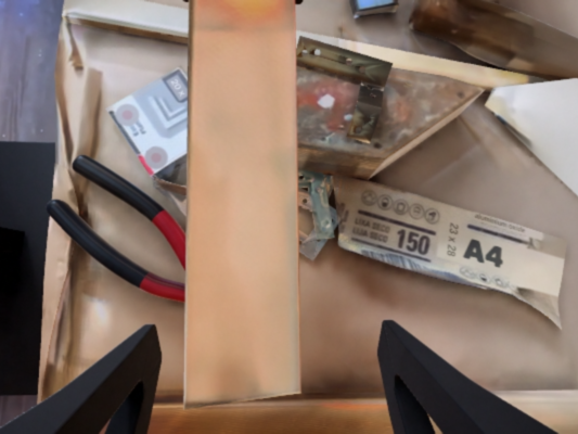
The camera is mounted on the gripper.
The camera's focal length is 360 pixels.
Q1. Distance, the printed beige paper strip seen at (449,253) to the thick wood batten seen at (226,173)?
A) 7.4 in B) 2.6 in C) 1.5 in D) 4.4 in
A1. A

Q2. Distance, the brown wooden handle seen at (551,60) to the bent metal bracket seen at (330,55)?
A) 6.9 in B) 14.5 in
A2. A

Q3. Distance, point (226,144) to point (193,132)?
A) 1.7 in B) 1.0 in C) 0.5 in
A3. C

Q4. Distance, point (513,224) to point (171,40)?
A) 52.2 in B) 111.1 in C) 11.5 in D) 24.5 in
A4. C

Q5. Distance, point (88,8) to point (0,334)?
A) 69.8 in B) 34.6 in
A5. B

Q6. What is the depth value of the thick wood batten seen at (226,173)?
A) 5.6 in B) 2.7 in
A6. A

